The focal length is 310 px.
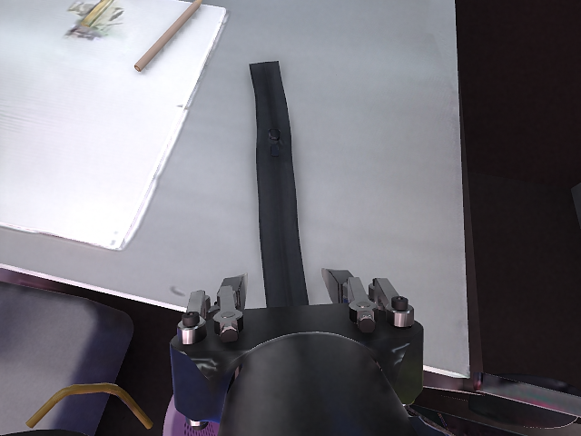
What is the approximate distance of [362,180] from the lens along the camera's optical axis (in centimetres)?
27.5

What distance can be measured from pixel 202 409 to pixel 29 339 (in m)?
0.796

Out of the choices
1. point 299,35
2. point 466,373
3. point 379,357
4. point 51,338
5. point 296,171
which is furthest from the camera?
point 51,338

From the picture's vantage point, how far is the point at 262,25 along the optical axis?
36.4cm

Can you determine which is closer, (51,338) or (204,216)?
(204,216)

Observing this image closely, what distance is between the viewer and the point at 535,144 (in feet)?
2.489

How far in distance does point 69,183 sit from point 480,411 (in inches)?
17.02

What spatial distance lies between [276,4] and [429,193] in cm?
30.1

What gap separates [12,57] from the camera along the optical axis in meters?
0.324

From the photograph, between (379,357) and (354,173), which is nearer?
(379,357)

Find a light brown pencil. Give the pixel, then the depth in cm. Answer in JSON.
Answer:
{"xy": [161, 44], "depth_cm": 33.0}

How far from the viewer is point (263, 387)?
6.9 centimetres

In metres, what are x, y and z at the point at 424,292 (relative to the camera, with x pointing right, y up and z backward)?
(0.101, -0.056, -0.233)

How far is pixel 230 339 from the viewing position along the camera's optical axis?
109mm

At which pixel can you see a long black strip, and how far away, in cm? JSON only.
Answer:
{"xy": [270, 87], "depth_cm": 31.4}

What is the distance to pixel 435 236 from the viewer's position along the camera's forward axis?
9.97 inches

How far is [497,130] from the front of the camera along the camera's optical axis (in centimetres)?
74.0

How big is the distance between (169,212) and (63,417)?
657 millimetres

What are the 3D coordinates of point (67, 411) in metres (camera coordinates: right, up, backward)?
(-0.457, -0.395, -0.636)
